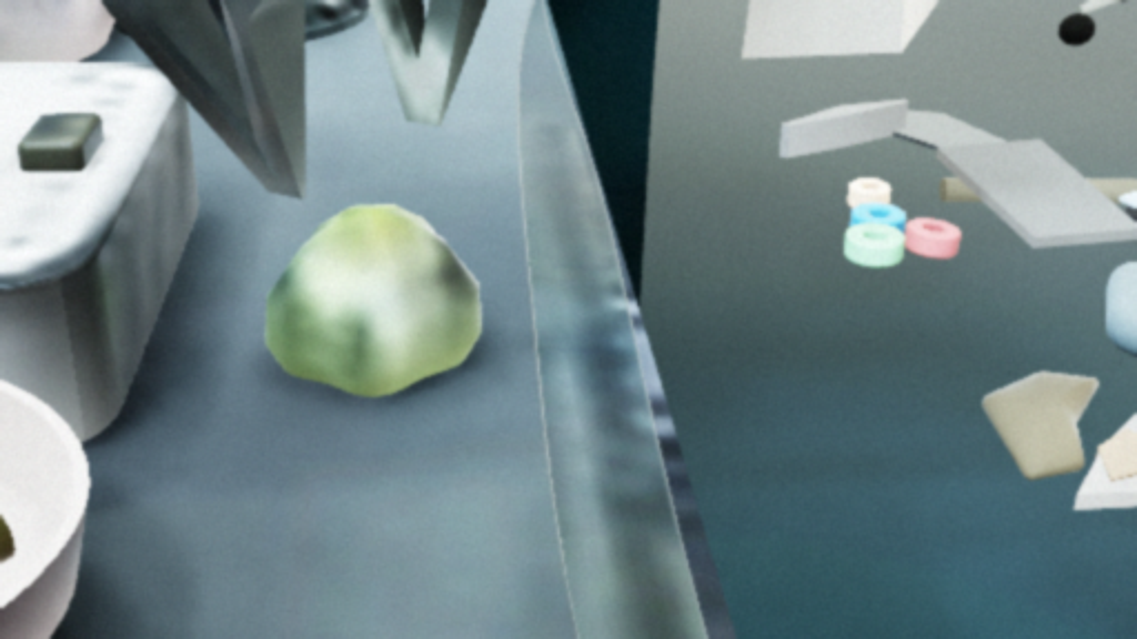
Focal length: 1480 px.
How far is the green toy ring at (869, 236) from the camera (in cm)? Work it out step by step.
Real span: about 3.8 cm
Opposite edges: (843, 240), (903, 250)
Span in the image = sqrt((903 - 843)^2 + (250 - 240)^2) = 61 px
Depth = focal length * real span / span in the image = 1480 * 3.8 / 61 = 92.2 cm
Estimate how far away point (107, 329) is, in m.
0.349
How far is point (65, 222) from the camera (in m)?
0.353
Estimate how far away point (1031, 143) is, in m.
1.115
